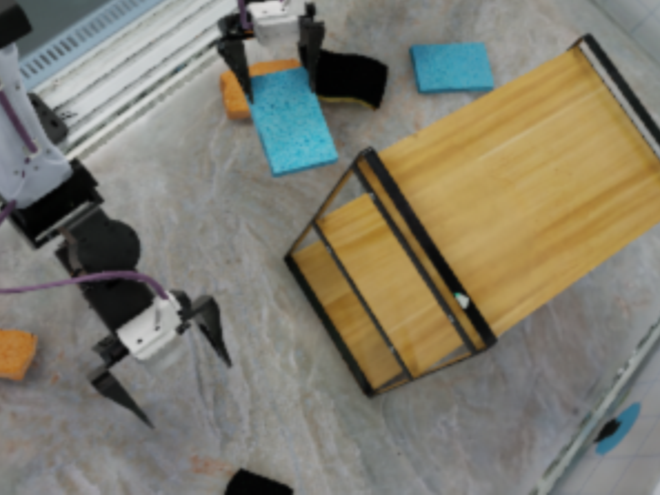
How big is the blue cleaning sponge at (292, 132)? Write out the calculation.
Real size ≈ 12.1 cm
Endpoints: (272, 73), (306, 170)
Size in pixels = √((306 − 272)² + (170 − 73)²) = 103 px
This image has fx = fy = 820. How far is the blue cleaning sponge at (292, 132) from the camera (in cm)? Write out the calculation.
Depth = focal length × real size / size in pixels = 820 × 12.1 / 103 = 96.3 cm
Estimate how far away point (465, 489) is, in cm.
102.0
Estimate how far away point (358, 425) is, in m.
1.011
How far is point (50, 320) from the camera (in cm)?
95.3
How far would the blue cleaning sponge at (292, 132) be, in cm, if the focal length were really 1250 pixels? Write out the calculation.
Depth = focal length × real size / size in pixels = 1250 × 12.1 / 103 = 146.8 cm
